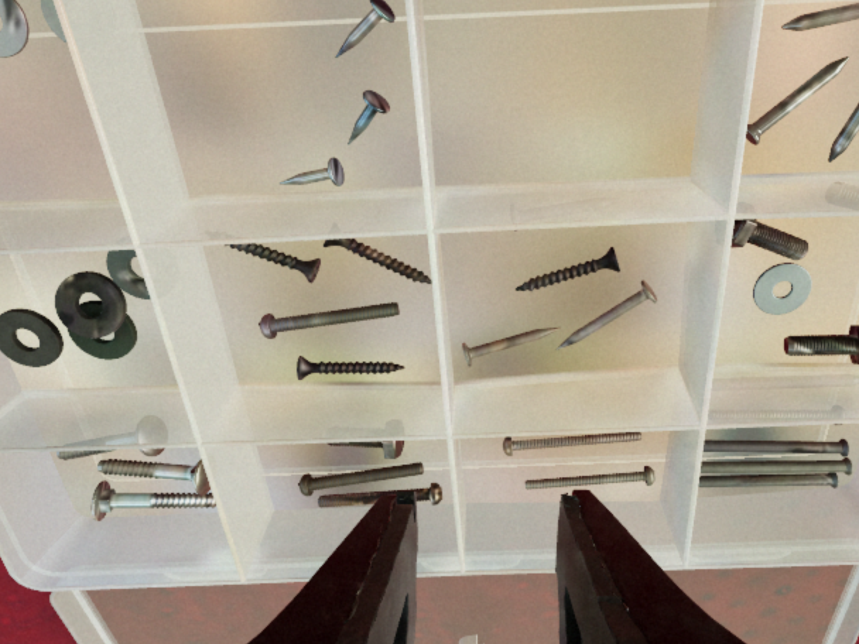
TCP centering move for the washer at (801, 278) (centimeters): 7.7 to the right, 1.0 up
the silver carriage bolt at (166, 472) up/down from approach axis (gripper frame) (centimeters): 4.6 down
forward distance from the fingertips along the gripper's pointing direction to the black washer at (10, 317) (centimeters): 6.9
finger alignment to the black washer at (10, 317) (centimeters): 11.8 to the left, 0.1 up
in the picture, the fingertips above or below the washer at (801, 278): below
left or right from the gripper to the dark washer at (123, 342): left
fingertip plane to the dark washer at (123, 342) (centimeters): 6.9
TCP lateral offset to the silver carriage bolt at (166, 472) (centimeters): 8.9 to the left
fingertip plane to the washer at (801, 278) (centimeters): 7.0
